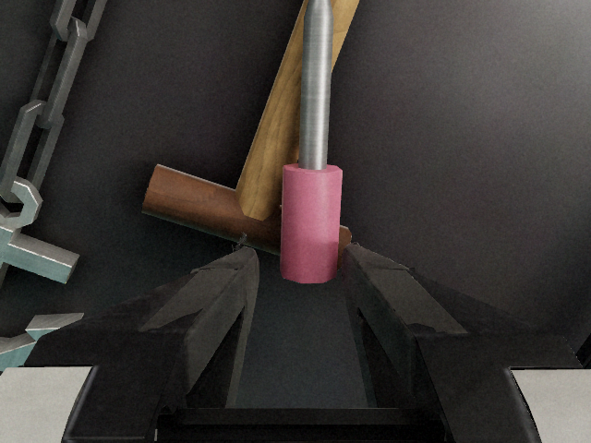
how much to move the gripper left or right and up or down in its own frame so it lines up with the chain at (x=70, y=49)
2.5 inches left, 2.1 inches up

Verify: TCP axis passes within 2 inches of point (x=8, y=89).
no

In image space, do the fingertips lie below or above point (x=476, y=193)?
below

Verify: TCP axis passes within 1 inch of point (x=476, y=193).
no

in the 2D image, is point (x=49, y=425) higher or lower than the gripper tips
lower

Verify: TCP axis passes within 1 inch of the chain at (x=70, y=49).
no

